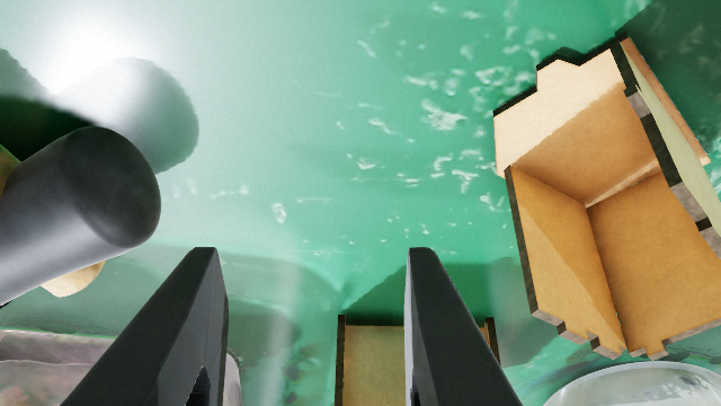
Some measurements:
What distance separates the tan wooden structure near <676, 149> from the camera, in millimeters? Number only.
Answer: 171
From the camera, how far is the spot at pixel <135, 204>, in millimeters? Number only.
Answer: 199
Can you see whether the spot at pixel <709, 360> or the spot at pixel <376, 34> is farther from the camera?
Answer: spot at pixel <709, 360>
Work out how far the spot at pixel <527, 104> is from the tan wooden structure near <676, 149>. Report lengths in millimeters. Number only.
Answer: 44
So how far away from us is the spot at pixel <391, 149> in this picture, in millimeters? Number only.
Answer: 218
